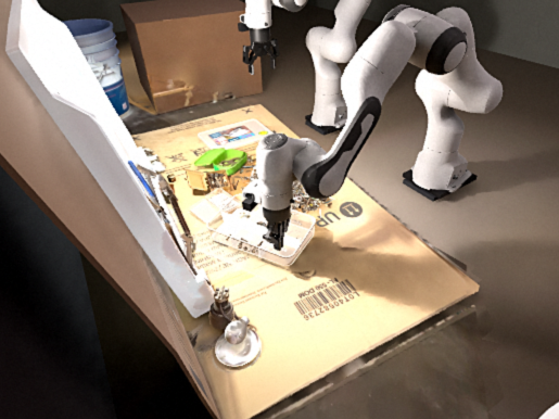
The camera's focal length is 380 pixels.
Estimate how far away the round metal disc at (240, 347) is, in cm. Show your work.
Actual size ≈ 10.4 cm
Opposite edges: (214, 353), (260, 343)
Size in the image = √((260 - 214)² + (353 - 343)²) = 47 px
Distance = focal length · actual size / size in the image = 380 · 10.4 / 47 = 84.1 cm
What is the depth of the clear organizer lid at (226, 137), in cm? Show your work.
Actual size ≈ 29.4 cm
Opposite edges: (205, 143), (266, 127)
Size in the image = √((266 - 205)² + (143 - 127)²) = 63 px
Distance = focal length · actual size / size in the image = 380 · 29.4 / 63 = 177.3 cm
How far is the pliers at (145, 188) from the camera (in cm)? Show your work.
Actual size ≈ 21.1 cm
Opposite edges: (128, 160), (167, 222)
Size in the image = √((167 - 128)² + (222 - 160)²) = 73 px
Distance = focal length · actual size / size in the image = 380 · 21.1 / 73 = 109.8 cm
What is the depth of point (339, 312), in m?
0.94
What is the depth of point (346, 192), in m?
1.32
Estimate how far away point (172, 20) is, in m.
1.71
